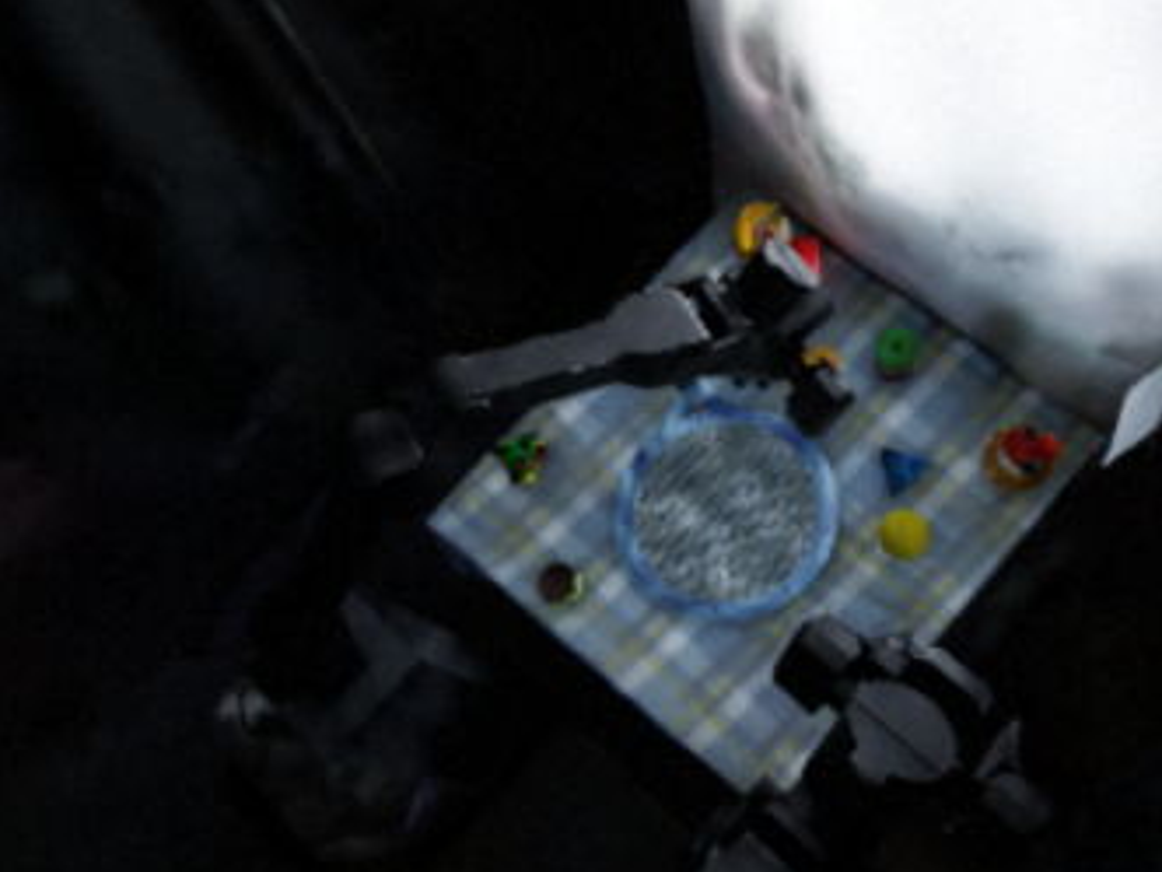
What's the actual width of the blue racket? I'd say 22.9 cm.
At what distance from the camera does the blue racket appear? Roughly 95.8 cm from the viewpoint.
